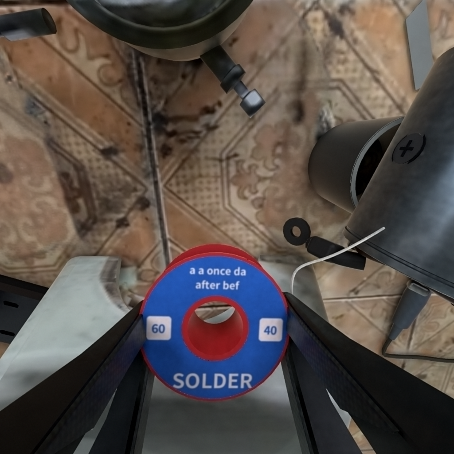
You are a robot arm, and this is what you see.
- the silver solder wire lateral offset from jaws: 0.04 m to the right.
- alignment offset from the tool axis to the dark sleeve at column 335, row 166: 0.10 m to the right; 0.03 m up.
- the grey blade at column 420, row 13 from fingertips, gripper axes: 0.18 m to the right; 0.14 m up; 0.18 m forward.
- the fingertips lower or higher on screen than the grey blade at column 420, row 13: Lower.
